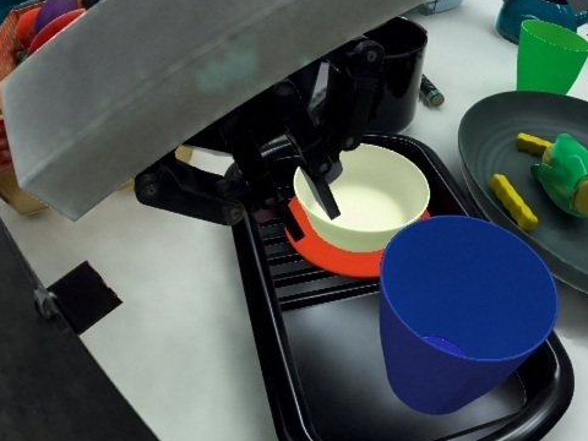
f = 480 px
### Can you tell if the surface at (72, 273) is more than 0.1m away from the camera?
yep

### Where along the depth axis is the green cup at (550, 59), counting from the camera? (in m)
I'd estimate 0.405m.

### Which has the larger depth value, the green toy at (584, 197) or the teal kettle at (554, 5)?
The teal kettle is the farther one.

